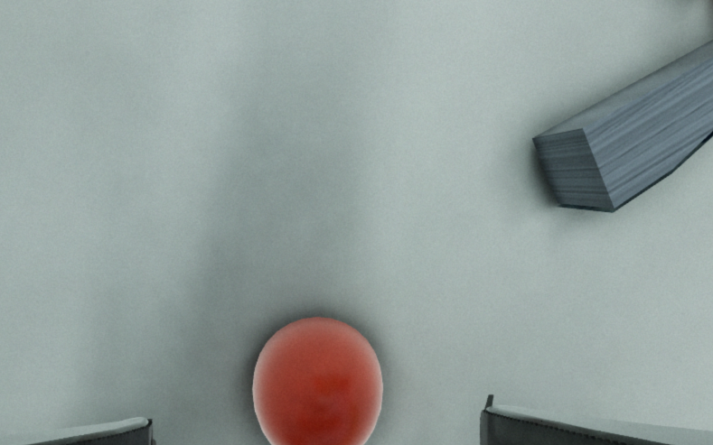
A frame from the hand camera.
Please compare the spot at pixel (x=300, y=388) and the spot at pixel (x=609, y=67) and say which is nearer to the camera.
the spot at pixel (x=300, y=388)

So how far away from us is the spot at pixel (x=335, y=227) in this picture?
approx. 131 mm

does the spot at pixel (x=534, y=308) exceed 300 mm in distance from the camera
nope

What's the depth of the spot at pixel (x=514, y=235) in this frame?
approx. 133 mm

